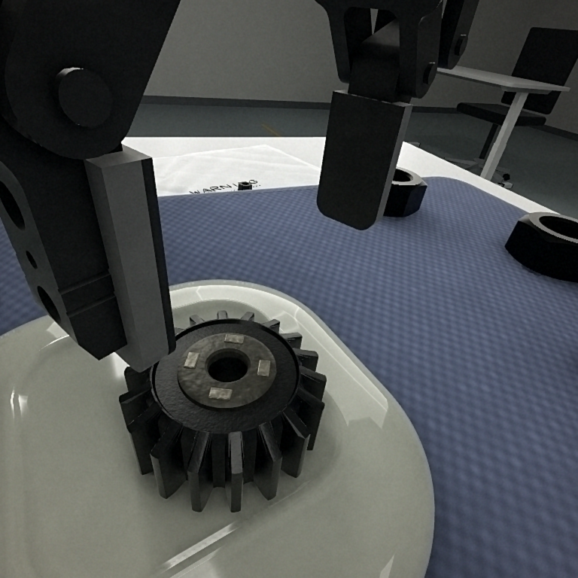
Distance from camera: which is greater, the black nut at 540,250 or the surface at 222,451? Tell me briefly. Probably the black nut at 540,250.
Distance from camera: which is greater, the surface at 88,47 or the surface at 269,500? Tell me briefly. Probably the surface at 269,500.
Distance from camera: which is greater, the surface at 10,303 or the surface at 58,551? Tell me briefly. Probably the surface at 10,303.
please estimate depth for the surface at 46,497
Answer in millimetres. Tell me briefly. Looks like 86 mm.
